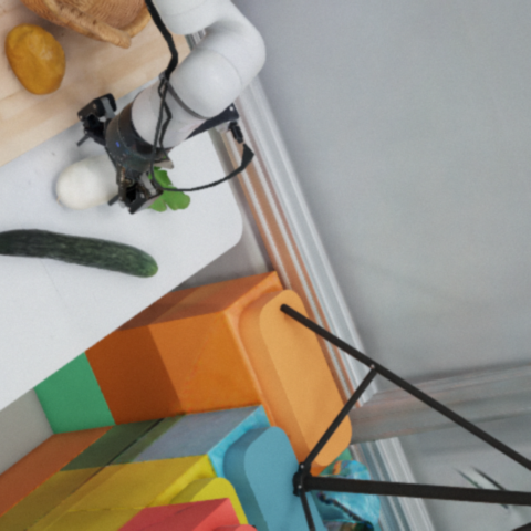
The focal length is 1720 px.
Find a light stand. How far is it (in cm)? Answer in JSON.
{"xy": [300, 483], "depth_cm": 251.9}
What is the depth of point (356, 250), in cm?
265.3
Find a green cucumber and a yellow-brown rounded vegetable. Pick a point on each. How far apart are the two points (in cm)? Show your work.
Green cucumber: pixel (124, 263), depth ≈ 218.9 cm
Yellow-brown rounded vegetable: pixel (44, 73), depth ≈ 209.8 cm
Difference across the image ≈ 25.0 cm
Depth difference = 218.9 − 209.8 = 9.1 cm
Total distance = √(difference across the image² + depth difference²) = √(25.0² + 9.1²) = 26.6 cm
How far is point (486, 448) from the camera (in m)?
2.664
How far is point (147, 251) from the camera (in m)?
2.283
